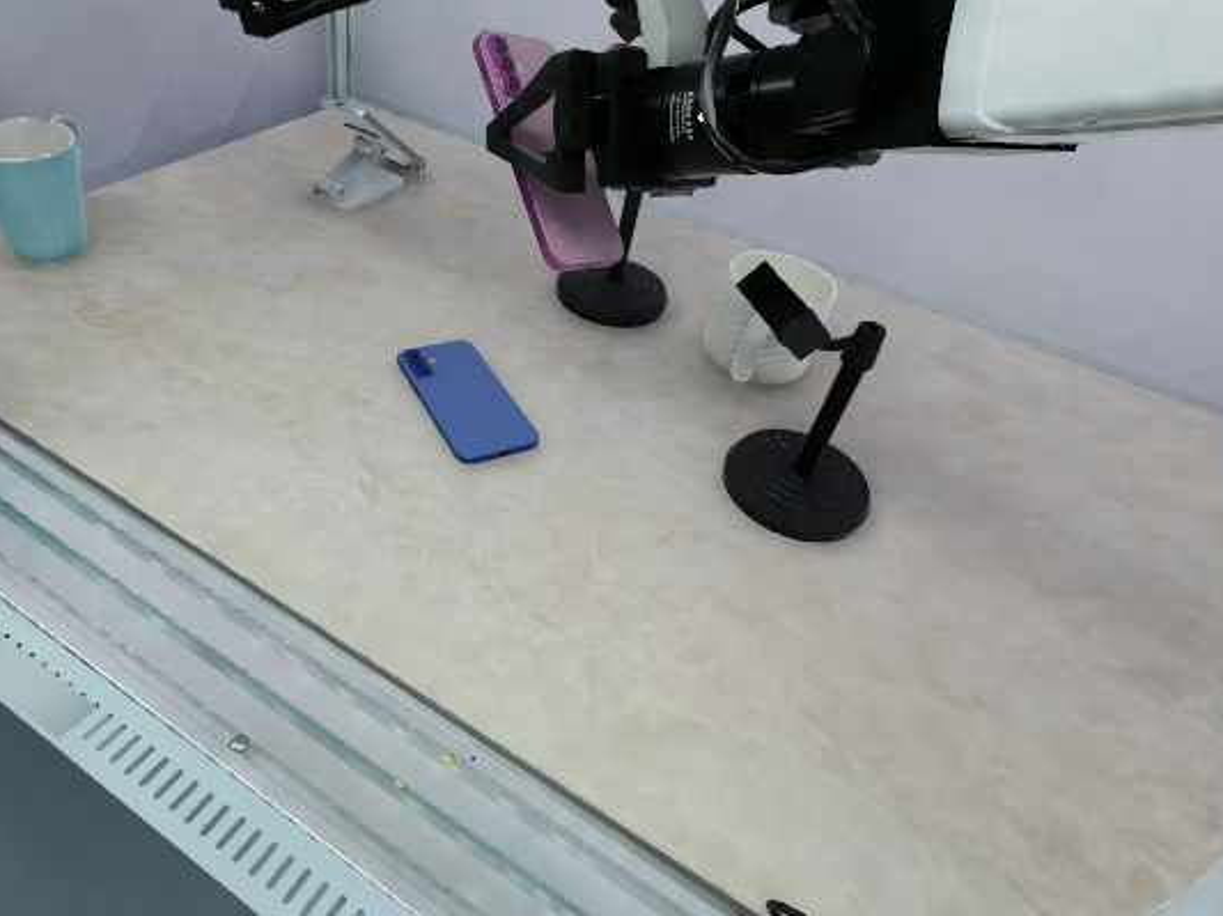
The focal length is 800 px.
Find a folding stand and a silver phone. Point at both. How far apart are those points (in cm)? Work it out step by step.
Folding stand: pixel (365, 184), depth ≈ 92.9 cm
Silver phone: pixel (370, 125), depth ≈ 85.6 cm
Difference in the image plane ≈ 4.3 cm
Depth difference = 92.9 - 85.6 = 7.3 cm
Total distance = √(difference in the image plane² + depth difference²) = √(4.3² + 7.3²) = 8.5 cm
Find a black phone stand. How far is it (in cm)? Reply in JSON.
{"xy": [831, 490], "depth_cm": 60.8}
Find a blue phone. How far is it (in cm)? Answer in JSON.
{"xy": [439, 377], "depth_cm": 67.3}
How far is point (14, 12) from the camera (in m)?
0.764
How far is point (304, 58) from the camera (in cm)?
109.8
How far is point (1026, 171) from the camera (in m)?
0.796
